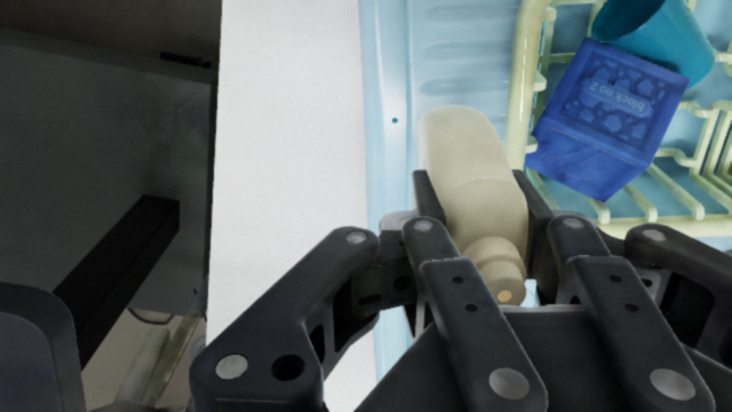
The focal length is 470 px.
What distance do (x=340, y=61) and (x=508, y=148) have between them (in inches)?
5.52

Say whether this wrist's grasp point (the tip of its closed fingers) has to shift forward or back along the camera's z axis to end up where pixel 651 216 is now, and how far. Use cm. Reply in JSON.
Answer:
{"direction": "forward", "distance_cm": 8.2}

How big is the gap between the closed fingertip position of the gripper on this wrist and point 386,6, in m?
0.095

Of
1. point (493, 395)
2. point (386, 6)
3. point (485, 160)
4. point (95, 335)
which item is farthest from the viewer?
point (95, 335)

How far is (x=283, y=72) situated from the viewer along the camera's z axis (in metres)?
0.320

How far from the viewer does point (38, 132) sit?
2.724ft

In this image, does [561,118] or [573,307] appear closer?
[573,307]

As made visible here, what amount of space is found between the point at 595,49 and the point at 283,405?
23.1 cm

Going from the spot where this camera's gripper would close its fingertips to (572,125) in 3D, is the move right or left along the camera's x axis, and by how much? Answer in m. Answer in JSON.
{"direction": "right", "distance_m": 0.062}

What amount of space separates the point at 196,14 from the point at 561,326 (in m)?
0.989

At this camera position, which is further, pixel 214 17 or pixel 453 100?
pixel 214 17

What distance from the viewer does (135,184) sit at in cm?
87.8

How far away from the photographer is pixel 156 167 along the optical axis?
2.825 ft

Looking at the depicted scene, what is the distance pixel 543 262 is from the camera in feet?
0.425

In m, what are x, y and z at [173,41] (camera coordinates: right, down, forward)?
(-0.388, -0.331, 0.943)

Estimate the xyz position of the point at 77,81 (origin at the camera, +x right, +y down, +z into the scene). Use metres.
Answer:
(-0.486, -0.209, 0.787)

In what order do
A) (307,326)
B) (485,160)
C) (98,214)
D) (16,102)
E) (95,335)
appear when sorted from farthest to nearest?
(98,214)
(16,102)
(95,335)
(485,160)
(307,326)

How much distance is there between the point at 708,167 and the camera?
28.0 cm

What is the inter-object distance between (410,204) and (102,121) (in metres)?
0.761

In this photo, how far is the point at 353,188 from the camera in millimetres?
362

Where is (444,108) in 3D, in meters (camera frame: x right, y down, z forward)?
(0.029, -0.037, 0.176)

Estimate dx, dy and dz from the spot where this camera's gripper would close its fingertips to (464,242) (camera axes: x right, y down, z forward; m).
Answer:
(-0.007, 0.015, -0.036)

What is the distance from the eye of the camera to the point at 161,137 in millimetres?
833

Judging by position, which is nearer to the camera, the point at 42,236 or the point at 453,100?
the point at 453,100

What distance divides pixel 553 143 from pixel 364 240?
6.33 inches

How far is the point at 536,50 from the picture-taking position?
20.7cm
